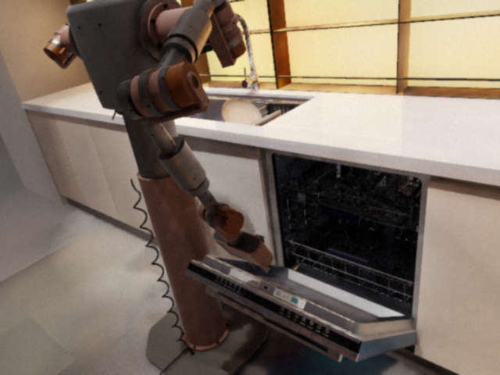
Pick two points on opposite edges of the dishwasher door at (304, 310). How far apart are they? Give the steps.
Real span ≈ 67.0 cm
Endpoints: (189, 264), (399, 349)
Apparent span = √((399 - 189)² + (349 - 264)²) = 227 px
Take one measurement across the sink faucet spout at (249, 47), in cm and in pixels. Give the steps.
Real span ≈ 24.3 cm
Endpoints: (241, 16), (254, 67)
Apparent span = √((254 - 241)² + (67 - 16)²) = 53 px
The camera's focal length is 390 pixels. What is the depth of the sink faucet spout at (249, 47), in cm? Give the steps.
Depth = focal length × real span / apparent span = 390 × 24.3 / 53 = 178.8 cm
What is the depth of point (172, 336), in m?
1.700
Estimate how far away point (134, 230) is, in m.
2.514
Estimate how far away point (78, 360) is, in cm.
168.5
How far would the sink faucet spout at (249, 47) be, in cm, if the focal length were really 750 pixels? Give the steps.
Depth = focal length × real span / apparent span = 750 × 24.3 / 53 = 343.9 cm
